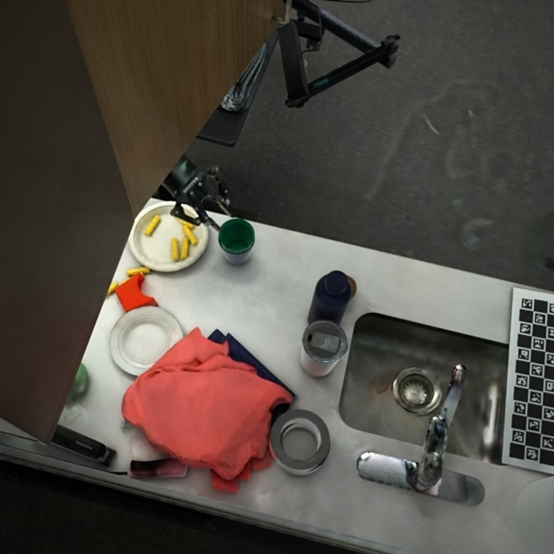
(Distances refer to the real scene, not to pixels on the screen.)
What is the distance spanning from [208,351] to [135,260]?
0.285m

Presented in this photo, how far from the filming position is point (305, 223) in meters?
2.512

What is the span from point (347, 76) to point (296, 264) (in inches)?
16.79

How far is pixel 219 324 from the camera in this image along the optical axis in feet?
4.619

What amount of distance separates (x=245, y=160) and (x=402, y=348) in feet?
4.321

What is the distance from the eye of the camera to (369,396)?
59.45 inches

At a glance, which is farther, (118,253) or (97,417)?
(97,417)

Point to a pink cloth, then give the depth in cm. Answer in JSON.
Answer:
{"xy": [237, 415], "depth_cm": 127.6}

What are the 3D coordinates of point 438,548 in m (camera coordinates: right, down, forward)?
(0.312, 0.524, 1.243)

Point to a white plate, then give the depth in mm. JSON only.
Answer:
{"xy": [170, 228], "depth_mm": 1495}

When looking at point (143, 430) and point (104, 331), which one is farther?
point (104, 331)

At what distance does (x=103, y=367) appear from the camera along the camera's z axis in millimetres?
1358

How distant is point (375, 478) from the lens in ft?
4.194

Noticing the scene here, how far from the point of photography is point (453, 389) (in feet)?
4.027

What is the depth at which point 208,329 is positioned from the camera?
4.599 ft

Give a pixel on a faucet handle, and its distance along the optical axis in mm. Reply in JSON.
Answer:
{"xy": [432, 474], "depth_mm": 1199}

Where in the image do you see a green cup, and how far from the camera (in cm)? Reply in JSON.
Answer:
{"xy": [241, 234], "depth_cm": 144.9}

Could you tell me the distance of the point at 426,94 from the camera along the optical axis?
2797 millimetres

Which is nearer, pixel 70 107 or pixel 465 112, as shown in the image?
pixel 70 107

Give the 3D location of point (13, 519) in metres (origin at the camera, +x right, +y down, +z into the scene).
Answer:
(-0.832, 0.767, 2.033)

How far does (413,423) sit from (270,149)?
1.484 metres
